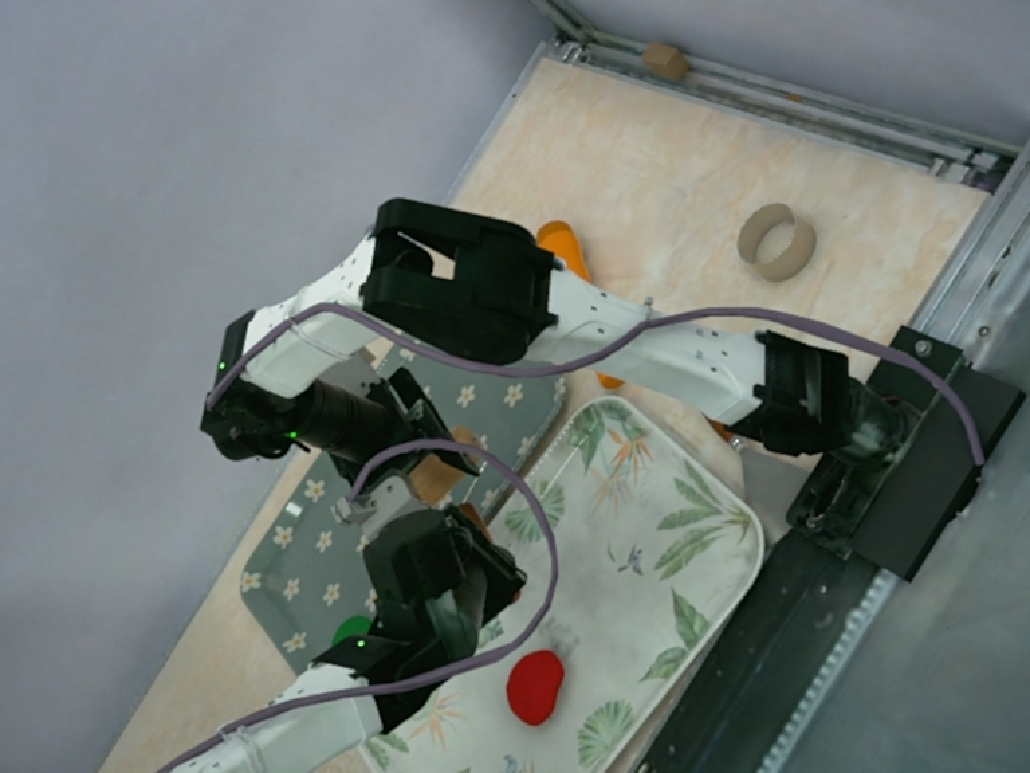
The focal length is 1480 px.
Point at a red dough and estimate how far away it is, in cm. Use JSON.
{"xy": [539, 701], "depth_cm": 139.2}
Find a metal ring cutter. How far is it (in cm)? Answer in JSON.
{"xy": [790, 255], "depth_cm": 141.1}
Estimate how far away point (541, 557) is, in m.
1.495
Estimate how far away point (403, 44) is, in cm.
178.3
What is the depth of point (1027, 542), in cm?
114.9
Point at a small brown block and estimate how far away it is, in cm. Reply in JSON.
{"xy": [660, 61], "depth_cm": 172.6}
